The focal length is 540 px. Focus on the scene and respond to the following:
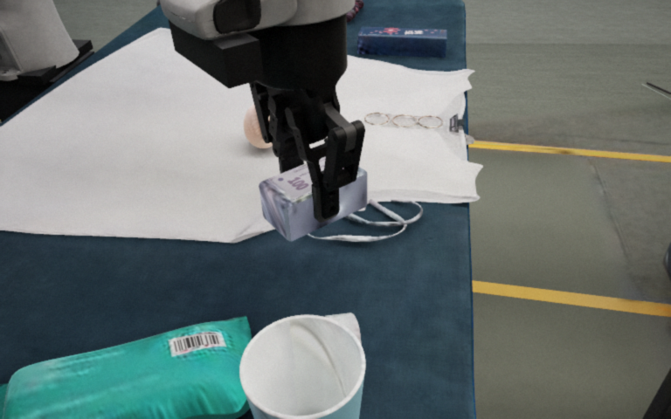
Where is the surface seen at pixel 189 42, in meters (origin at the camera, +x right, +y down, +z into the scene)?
(-0.099, -0.113, 0.367)

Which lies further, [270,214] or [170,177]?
[170,177]

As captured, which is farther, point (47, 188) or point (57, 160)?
point (57, 160)

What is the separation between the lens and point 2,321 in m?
0.504

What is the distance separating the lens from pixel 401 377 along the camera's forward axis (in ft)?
1.449

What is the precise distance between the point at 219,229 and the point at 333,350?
0.885ft

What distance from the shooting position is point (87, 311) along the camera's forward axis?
0.511 meters

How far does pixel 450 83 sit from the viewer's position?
0.874m

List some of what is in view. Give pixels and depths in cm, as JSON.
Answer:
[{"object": "dark blue patterned box", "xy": [416, 42], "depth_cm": 95.4}]

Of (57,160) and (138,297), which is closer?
(138,297)

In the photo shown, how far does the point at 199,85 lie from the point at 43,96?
0.256 metres

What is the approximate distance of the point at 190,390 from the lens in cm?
39.9

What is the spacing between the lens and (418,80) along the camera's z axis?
0.887 metres

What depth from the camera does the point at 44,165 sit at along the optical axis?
71.6 cm

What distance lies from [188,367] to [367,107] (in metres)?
0.514

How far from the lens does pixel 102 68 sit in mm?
971

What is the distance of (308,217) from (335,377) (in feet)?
0.454

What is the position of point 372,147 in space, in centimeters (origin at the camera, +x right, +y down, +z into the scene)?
(5.0, -8.4, 72.6)
